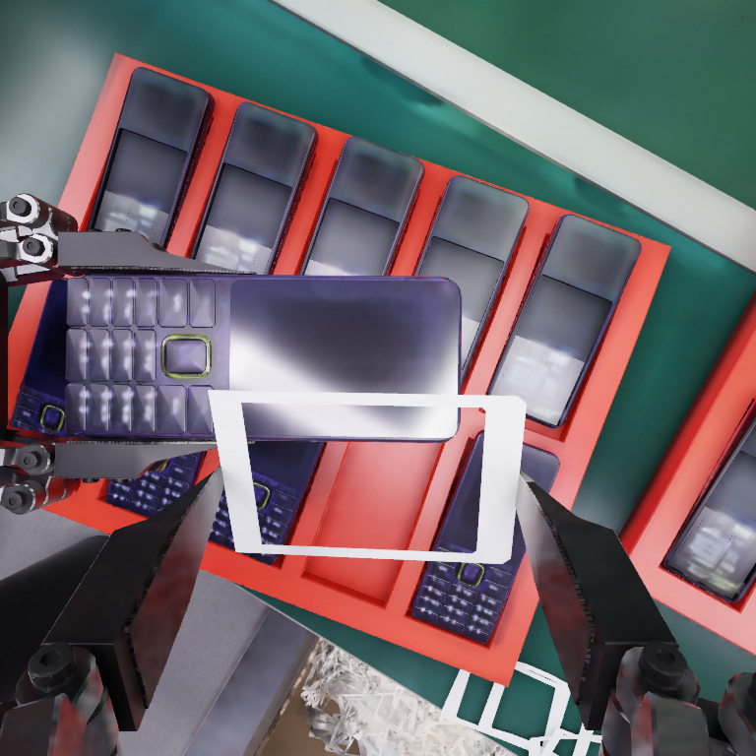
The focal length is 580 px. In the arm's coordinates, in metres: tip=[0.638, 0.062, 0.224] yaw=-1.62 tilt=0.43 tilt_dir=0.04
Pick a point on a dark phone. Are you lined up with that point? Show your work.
Dark phone: pixel (566, 273)
Spot straight below the gripper: (389, 414)
Error right in the image ≈ 0.109 m
Error up in the image ≈ 0.087 m
Image right, in the arm's axes = (cos(yaw), sin(yaw)) = (cos(-1.62), sin(-1.62)) = (-0.049, -0.999)
Image up, in the arm's axes = (-sin(yaw), cos(yaw)) = (0.999, -0.049)
Move = error right × image right + error up × image up = 0.109 × (-0.049, -0.999) + 0.087 × (0.999, -0.049) = (0.082, -0.113) m
Target = tip + move = (0.638, 0.062) + (0.082, -0.113) = (0.720, -0.051) m
Length of the move = √(0.082² + (-0.113)²) = 0.140 m
Lined up (within 0.02 m)? 0.140 ≥ 0.02, so no
